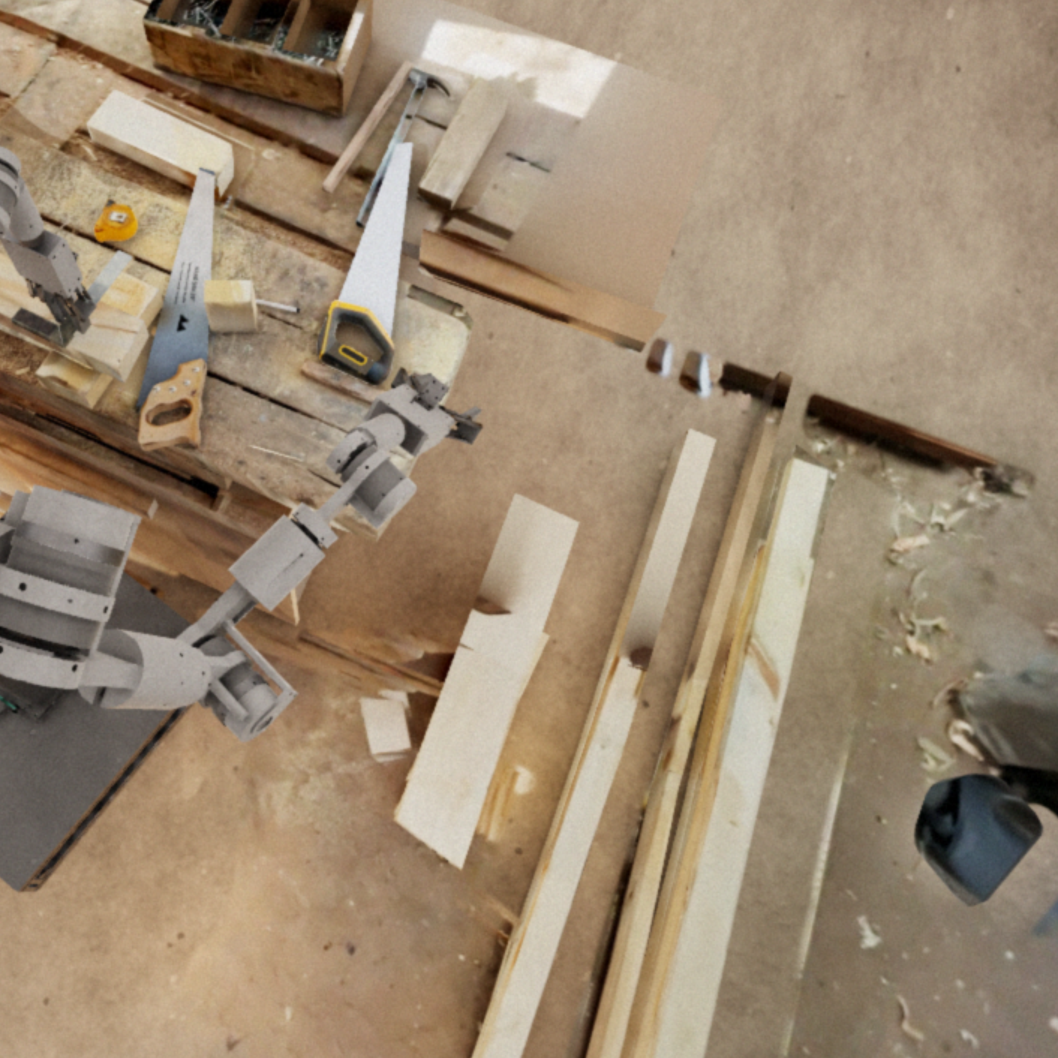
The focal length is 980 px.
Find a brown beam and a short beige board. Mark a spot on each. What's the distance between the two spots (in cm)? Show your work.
Brown beam: pixel (606, 318), depth ≈ 179.1 cm
Short beige board: pixel (459, 161), depth ≈ 188.5 cm
Offset in the image plane ≈ 41.7 cm
Depth offset = 188.5 - 179.1 = 9.4 cm
Distance = √(offset in the image plane² + depth offset²) = √(41.7² + 9.4²) = 42.7 cm
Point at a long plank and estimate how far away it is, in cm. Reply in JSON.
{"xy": [624, 964], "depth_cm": 220.1}
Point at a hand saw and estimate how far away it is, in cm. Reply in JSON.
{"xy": [173, 375], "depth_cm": 169.8}
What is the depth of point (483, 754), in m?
2.131
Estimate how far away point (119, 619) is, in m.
2.070
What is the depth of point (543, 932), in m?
2.182
